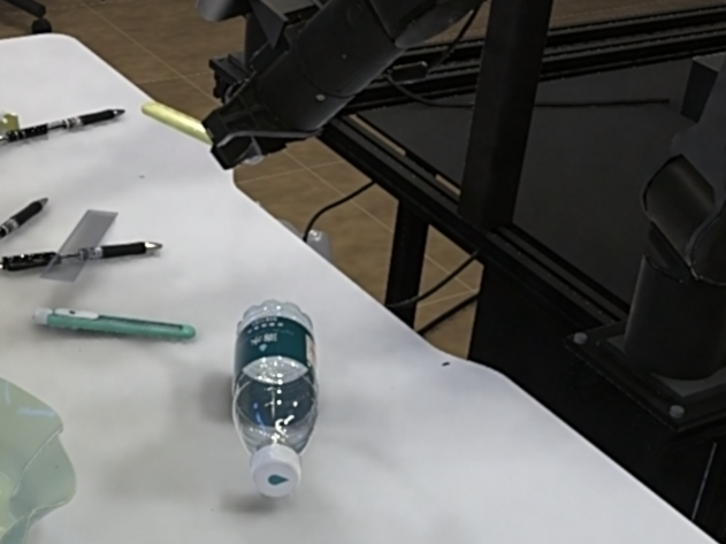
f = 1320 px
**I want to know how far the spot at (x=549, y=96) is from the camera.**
156.4 cm

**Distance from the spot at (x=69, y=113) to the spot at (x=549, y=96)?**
56.4 cm

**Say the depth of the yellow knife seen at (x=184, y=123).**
99.6 cm

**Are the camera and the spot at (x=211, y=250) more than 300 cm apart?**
no

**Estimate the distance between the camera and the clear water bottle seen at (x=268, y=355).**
90.4 cm

